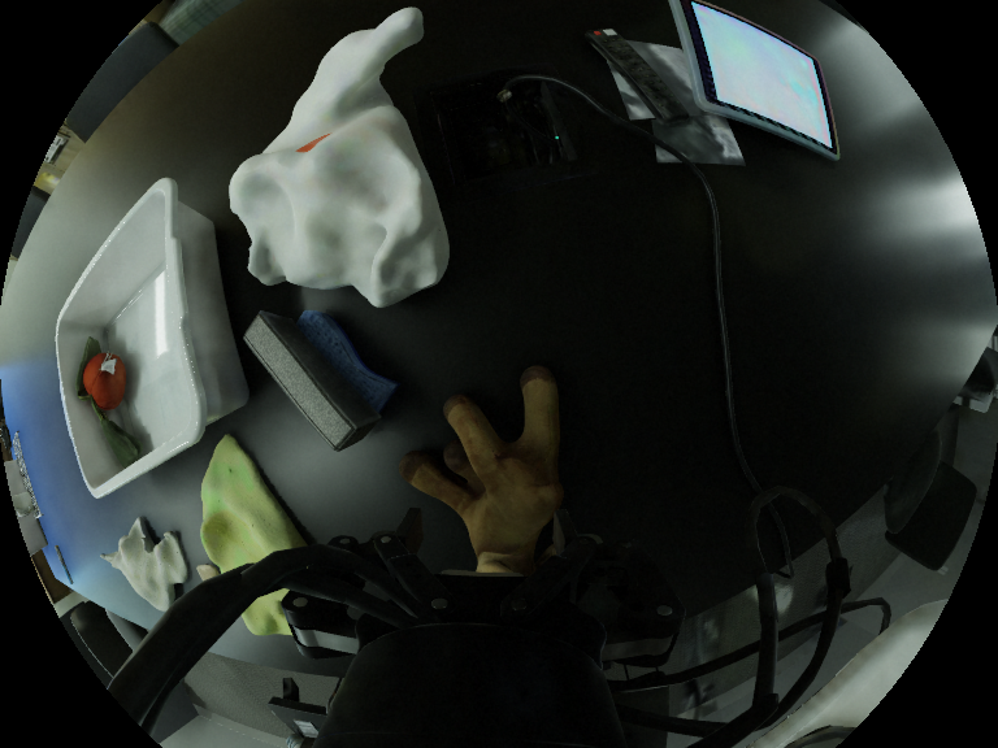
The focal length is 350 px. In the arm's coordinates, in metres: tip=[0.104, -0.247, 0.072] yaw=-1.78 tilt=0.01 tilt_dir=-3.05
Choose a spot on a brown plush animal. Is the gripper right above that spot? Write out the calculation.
Brown plush animal: pixel (504, 472)
Going straight down, the gripper lands at: (489, 491)
Offset right in the image ≈ 0.011 m
Offset up in the image ≈ 0.018 m
Image right, in the arm's axes = (cos(yaw), sin(yaw)) = (cos(-1.78), sin(-1.78)) = (-0.208, -0.978)
Image up, in the arm's axes = (-sin(yaw), cos(yaw)) = (0.978, -0.208)
Move = offset right × image right + offset up × image up = 0.011 × (-0.208, -0.978) + 0.018 × (0.978, -0.208) = (0.015, -0.015) m
New position = tip + move = (0.104, -0.247) + (0.015, -0.015) = (0.119, -0.262) m
Distance to move = √(0.015² + (-0.015)²) = 0.021 m
Lined up (within 0.02 m)? 0.021 ≥ 0.02, so no
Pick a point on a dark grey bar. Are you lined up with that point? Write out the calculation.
Dark grey bar: pixel (667, 113)
Going straight down, the gripper lands at: (489, 491)
Offset right in the image ≈ 0.186 m
Offset up in the image ≈ 0.360 m
Image right, in the arm's axes = (cos(yaw), sin(yaw)) = (cos(-1.78), sin(-1.78)) = (-0.208, -0.978)
Image up, in the arm's axes = (-sin(yaw), cos(yaw)) = (0.978, -0.208)
Move = offset right × image right + offset up × image up = 0.186 × (-0.208, -0.978) + 0.360 × (0.978, -0.208) = (0.313, -0.257) m
New position = tip + move = (0.104, -0.247) + (0.313, -0.257) = (0.417, -0.504) m
Distance to move = √(0.313² + (-0.257)²) = 0.405 m
Lined up (within 0.02 m)? 0.405 ≥ 0.02, so no
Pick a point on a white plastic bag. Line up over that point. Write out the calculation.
White plastic bag: pixel (337, 209)
Going straight down, the gripper lands at: (489, 491)
Offset right in the image ≈ -0.107 m
Offset up in the image ≈ 0.200 m
Image right, in the arm's axes = (cos(yaw), sin(yaw)) = (cos(-1.78), sin(-1.78)) = (-0.208, -0.978)
Image up, in the arm's axes = (-sin(yaw), cos(yaw)) = (0.978, -0.208)
Move = offset right × image right + offset up × image up = -0.107 × (-0.208, -0.978) + 0.200 × (0.978, -0.208) = (0.218, 0.063) m
New position = tip + move = (0.104, -0.247) + (0.218, 0.063) = (0.322, -0.184) m
Distance to move = √(0.218² + 0.063²) = 0.227 m
Lined up to begin with (within 0.02 m)? 0.227 ≥ 0.02, so no
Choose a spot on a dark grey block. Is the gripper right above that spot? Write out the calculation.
Dark grey block: pixel (291, 346)
Going straight down, the gripper lands at: (489, 491)
Offset right in the image ≈ -0.146 m
Offset up in the image ≈ 0.105 m
Image right, in the arm's axes = (cos(yaw), sin(yaw)) = (cos(-1.78), sin(-1.78)) = (-0.208, -0.978)
Image up, in the arm's axes = (-sin(yaw), cos(yaw)) = (0.978, -0.208)
Move = offset right × image right + offset up × image up = -0.146 × (-0.208, -0.978) + 0.105 × (0.978, -0.208) = (0.133, 0.121) m
New position = tip + move = (0.104, -0.247) + (0.133, 0.121) = (0.237, -0.126) m
Distance to move = √(0.133² + 0.121²) = 0.180 m
Lined up (within 0.02 m)? 0.180 ≥ 0.02, so no
